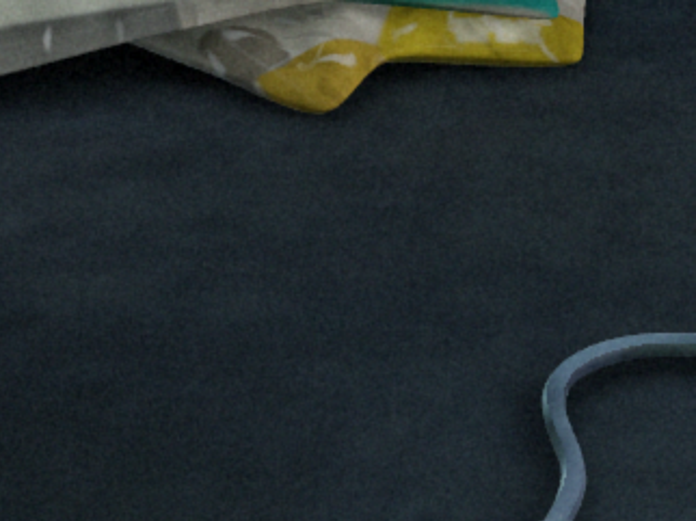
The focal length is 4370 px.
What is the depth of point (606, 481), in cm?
76.5
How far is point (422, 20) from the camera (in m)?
0.951
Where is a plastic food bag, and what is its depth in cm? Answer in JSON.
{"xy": [292, 48], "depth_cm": 94.1}
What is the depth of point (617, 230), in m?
0.866
